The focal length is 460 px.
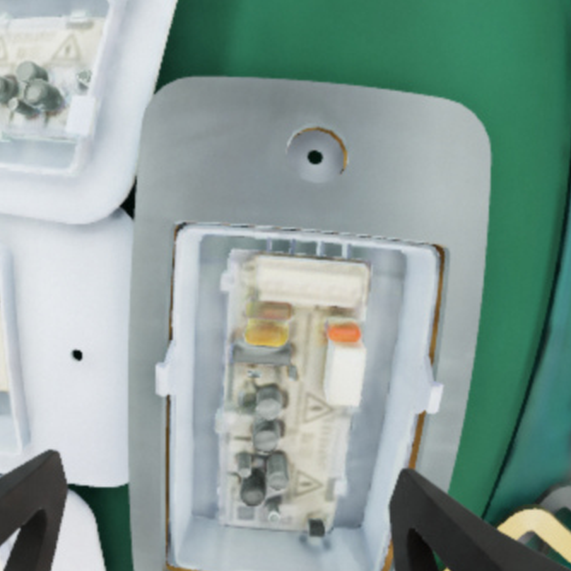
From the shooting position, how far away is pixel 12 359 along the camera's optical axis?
0.435 feet

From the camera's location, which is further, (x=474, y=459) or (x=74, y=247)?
(x=474, y=459)

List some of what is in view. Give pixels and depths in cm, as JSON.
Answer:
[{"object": "grey gasket", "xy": [429, 188], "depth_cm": 12.0}]

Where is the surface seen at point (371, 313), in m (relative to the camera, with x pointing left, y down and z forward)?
(-0.030, 0.009, 0.159)

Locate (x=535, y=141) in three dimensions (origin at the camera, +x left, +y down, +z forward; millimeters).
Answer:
(-96, -57, 155)

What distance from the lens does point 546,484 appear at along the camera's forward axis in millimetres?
173

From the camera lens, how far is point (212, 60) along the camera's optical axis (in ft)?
0.492

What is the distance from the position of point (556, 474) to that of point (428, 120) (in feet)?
0.531

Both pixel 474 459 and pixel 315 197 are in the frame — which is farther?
pixel 474 459

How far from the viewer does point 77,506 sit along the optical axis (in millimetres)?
149

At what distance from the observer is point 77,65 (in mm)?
137

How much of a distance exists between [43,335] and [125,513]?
0.303 ft

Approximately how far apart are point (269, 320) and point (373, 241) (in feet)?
0.137

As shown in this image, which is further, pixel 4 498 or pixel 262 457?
pixel 262 457

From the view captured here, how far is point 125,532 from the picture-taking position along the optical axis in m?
0.177

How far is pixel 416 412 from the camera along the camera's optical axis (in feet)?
0.430

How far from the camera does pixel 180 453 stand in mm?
141

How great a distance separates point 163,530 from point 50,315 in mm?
80
